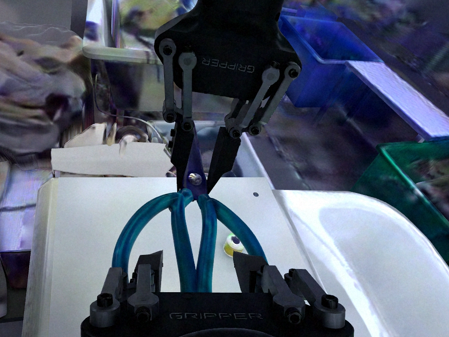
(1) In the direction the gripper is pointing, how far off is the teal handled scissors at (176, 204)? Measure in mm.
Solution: 20
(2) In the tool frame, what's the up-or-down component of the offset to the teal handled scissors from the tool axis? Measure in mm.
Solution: up 31
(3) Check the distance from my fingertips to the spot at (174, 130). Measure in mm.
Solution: 88
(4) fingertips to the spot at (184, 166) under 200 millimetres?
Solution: yes
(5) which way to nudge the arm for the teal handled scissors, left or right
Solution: left
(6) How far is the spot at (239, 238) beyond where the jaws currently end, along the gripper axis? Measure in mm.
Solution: 17
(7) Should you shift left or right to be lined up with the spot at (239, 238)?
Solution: right
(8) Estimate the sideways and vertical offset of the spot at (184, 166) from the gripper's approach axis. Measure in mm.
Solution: left 9, up 59
